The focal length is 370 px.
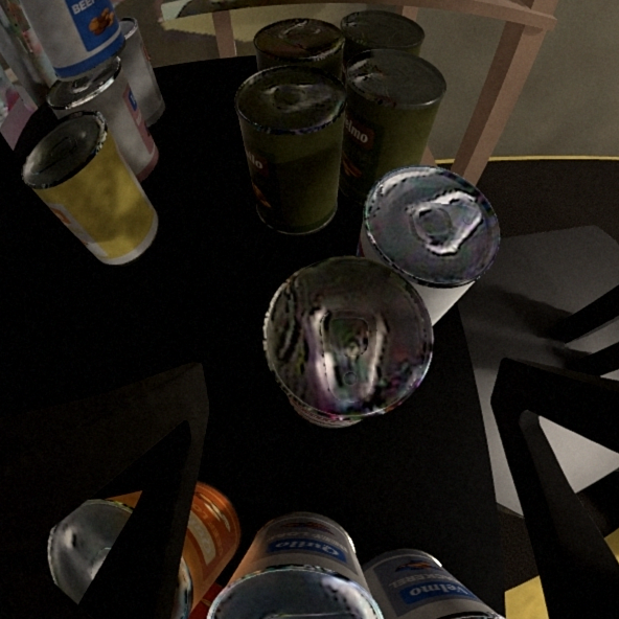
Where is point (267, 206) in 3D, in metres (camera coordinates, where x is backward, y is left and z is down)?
(-0.204, 0.024, -0.058)

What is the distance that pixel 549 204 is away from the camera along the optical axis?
1.108 m

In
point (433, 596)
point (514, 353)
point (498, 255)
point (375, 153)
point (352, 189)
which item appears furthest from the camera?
point (498, 255)

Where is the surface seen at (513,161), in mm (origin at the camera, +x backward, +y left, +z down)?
(-1173, -774, -542)

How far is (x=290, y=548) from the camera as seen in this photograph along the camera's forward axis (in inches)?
4.31

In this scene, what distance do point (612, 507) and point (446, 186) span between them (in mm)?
1251

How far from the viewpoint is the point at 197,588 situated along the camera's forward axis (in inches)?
3.66

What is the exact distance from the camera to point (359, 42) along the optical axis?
17.1 centimetres

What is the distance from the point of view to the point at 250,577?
0.090 m

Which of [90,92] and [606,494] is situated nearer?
[90,92]

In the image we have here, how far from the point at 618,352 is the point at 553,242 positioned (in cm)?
35.9

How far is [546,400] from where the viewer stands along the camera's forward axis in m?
0.062

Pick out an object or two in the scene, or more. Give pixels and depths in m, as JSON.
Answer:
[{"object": "silver topped can", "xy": [420, 233], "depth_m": 0.126}, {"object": "grey can", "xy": [335, 317], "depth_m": 0.116}, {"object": "olive green can", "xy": [308, 108], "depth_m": 0.151}]

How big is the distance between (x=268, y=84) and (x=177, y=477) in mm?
171

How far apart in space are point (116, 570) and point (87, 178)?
163 millimetres

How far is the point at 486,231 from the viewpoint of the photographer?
128 millimetres

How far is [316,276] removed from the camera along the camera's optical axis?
0.401 ft

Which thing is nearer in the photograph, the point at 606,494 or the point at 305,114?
the point at 305,114
